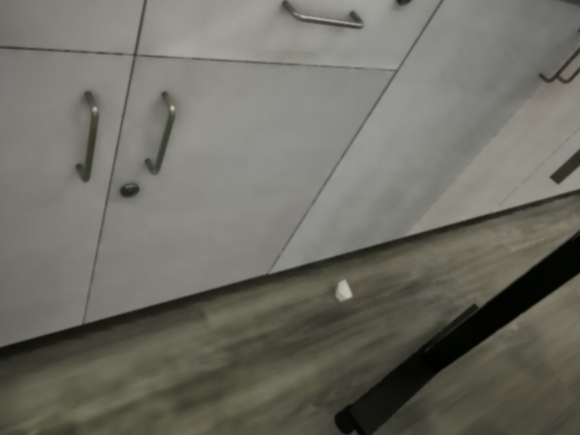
Question: I want to know how far pixel (x=523, y=95) is from the camera.
Answer: Roughly 39.7 inches

Question: When you look at this picture and think about how far things are from the camera, which would you say is nearer, pixel (x=487, y=79) or the cabinet door at (x=186, y=153)?
Answer: The cabinet door at (x=186, y=153)

Question: Which one is closer to the lens, pixel (x=462, y=14) or pixel (x=514, y=354), in this image?
Answer: Pixel (x=462, y=14)

Question: Work out which of pixel (x=356, y=246) and pixel (x=209, y=225) is closer to the camera.
Answer: Pixel (x=209, y=225)

